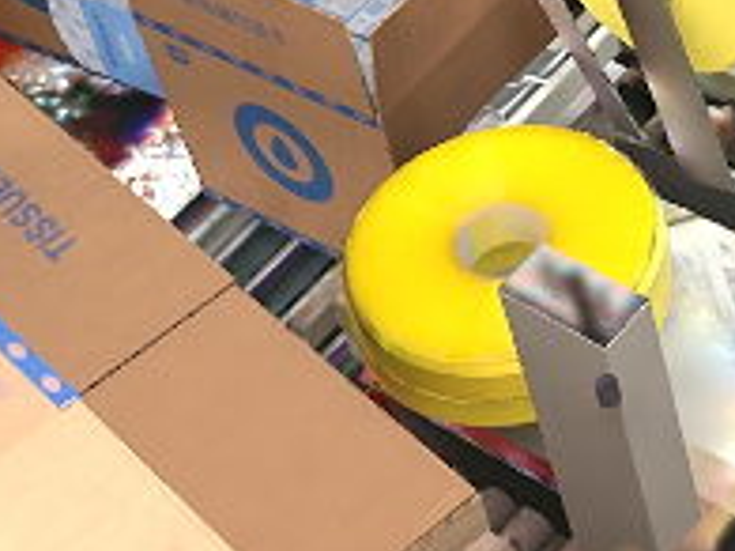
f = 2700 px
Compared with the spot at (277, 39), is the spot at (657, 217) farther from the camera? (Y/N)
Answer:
N
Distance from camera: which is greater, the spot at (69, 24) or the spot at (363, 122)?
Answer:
spot at (69, 24)
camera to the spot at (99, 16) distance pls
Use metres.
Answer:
3.35
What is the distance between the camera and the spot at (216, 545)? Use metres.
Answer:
1.85
